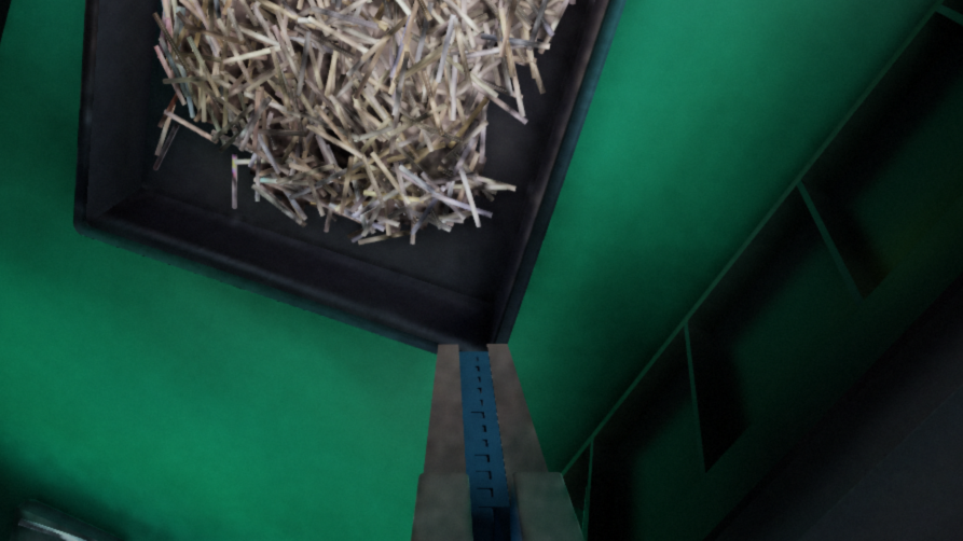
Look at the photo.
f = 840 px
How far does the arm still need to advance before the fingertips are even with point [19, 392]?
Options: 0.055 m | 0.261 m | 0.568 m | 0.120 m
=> 0.261 m
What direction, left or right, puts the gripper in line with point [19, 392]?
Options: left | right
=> left
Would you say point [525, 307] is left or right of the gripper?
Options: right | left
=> right
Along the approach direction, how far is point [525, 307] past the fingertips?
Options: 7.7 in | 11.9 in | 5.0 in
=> 7.7 in
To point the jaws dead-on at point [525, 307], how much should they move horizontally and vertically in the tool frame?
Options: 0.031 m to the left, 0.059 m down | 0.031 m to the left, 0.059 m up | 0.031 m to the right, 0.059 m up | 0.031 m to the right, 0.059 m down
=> 0.031 m to the right, 0.059 m down
